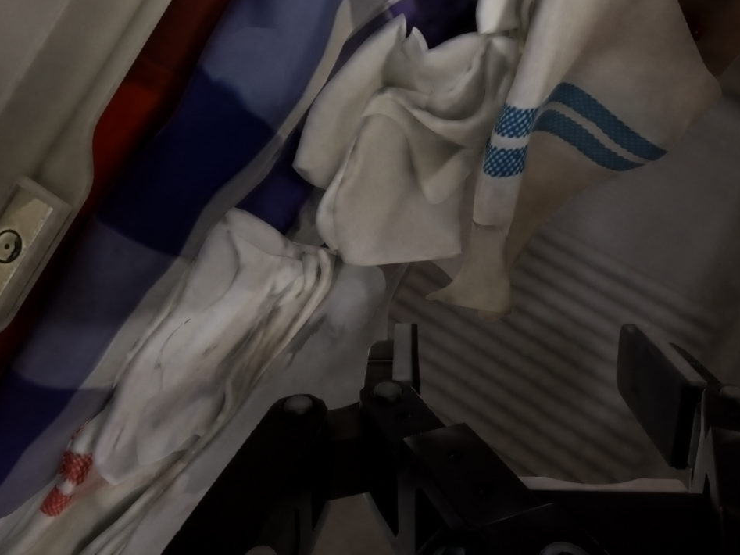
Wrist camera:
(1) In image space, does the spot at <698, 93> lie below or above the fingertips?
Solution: The spot at <698, 93> appears above the fingertips in the photo.
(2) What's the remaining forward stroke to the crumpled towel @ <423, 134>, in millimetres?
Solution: I'd say 87 mm.
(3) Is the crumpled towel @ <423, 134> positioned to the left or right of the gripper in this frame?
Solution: That's left.
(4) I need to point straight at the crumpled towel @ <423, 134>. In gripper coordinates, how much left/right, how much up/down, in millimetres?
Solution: The gripper should go 24 mm left and 59 mm up.
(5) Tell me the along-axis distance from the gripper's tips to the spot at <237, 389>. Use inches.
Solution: I'd say 1.8 in.
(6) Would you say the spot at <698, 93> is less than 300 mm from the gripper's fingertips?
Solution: Yes.
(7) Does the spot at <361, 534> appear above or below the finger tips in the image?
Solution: The spot at <361, 534> appears below the finger tips in the image.
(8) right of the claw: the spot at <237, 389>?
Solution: No.
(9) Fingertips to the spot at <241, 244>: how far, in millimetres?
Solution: 89 mm, roughly.
